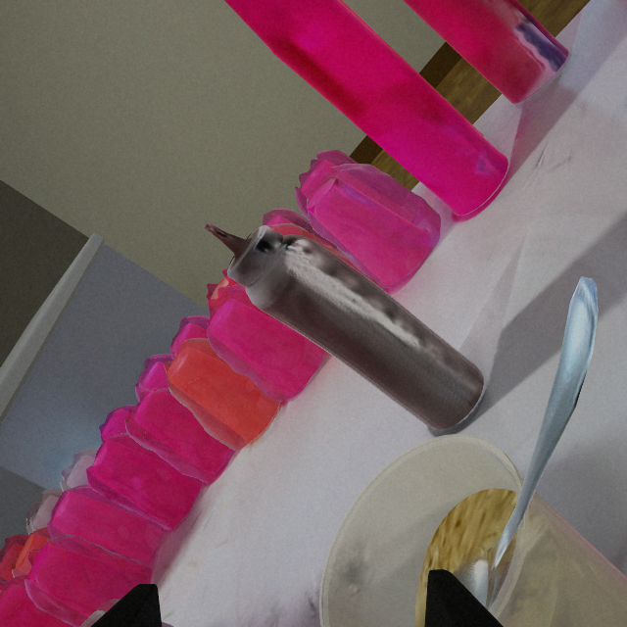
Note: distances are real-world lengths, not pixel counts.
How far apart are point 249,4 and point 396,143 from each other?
0.175 m

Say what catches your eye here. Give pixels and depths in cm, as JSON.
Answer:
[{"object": "brown squeeze bottle", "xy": [394, 333], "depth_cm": 45.9}, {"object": "spoon", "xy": [566, 405], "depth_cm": 18.3}, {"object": "wrapped cup", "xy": [347, 209], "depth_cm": 66.2}]

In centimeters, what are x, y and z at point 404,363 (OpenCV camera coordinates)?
(6.1, 3.4, 46.6)

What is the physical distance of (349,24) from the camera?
593 millimetres

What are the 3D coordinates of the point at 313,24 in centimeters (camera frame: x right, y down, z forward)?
(0.0, -24.3, 58.1)

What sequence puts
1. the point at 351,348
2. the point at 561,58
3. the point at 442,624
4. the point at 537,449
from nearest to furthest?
the point at 442,624 < the point at 537,449 < the point at 351,348 < the point at 561,58

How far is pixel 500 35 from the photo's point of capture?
0.654 metres

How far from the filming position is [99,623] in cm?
9.0

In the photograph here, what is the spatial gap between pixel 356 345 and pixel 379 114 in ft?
0.845

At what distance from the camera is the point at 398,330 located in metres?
0.460

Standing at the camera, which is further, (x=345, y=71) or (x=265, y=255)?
(x=345, y=71)

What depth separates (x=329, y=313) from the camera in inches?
17.48

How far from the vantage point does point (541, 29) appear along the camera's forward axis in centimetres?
66.9

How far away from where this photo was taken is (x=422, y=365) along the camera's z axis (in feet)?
1.538

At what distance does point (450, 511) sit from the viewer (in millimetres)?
305

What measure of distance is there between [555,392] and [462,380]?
0.961 feet

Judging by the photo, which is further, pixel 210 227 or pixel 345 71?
pixel 345 71

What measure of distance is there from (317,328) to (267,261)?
0.057 m
